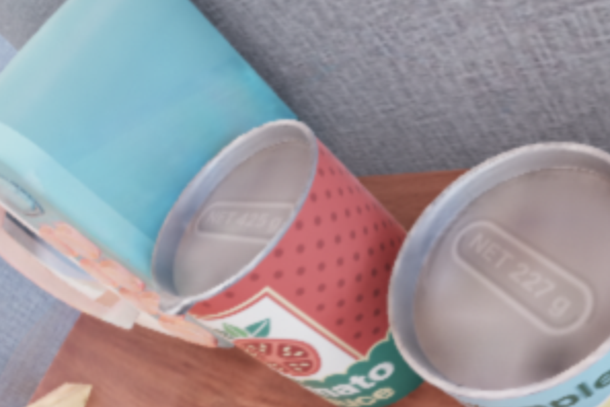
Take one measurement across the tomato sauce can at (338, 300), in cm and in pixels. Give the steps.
Real span ≈ 5.9 cm
Edges: (284, 375), (396, 222)
Apparent span = √((396 - 284)² + (375 - 222)²) = 190 px
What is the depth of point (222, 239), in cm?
16.3
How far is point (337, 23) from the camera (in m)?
0.207
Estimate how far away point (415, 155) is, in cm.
25.5
